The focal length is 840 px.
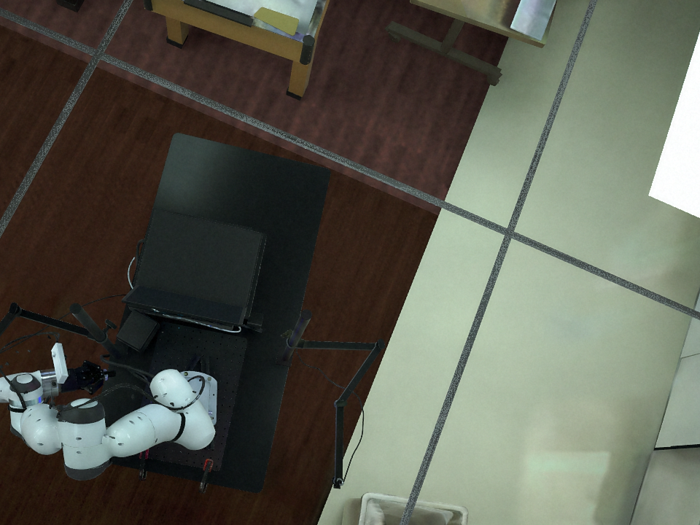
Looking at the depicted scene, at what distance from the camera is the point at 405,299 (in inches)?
153.27

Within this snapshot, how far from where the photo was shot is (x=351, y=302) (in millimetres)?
3853

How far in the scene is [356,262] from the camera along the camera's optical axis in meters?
3.90

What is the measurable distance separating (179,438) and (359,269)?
166.7cm

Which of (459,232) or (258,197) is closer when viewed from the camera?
(258,197)

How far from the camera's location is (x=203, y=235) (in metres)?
2.83

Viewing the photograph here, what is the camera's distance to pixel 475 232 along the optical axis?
4023mm

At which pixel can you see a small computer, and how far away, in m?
(137, 335), 2.825 m

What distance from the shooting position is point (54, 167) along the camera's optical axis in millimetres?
3815

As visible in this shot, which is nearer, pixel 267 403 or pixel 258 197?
pixel 267 403

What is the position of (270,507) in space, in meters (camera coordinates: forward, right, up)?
(3.578, -0.342, -1.051)

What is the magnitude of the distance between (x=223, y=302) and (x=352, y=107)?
1649mm

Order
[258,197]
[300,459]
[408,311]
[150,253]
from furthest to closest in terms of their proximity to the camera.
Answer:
[408,311], [300,459], [258,197], [150,253]

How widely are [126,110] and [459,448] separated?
2.19 m

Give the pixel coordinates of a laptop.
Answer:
(196,254)

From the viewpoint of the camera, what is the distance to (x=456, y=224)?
158.29 inches

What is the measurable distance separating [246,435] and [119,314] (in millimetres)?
1133

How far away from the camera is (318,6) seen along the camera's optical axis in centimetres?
333.8

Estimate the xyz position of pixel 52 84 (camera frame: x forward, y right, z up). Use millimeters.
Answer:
(3912, -1390, 834)
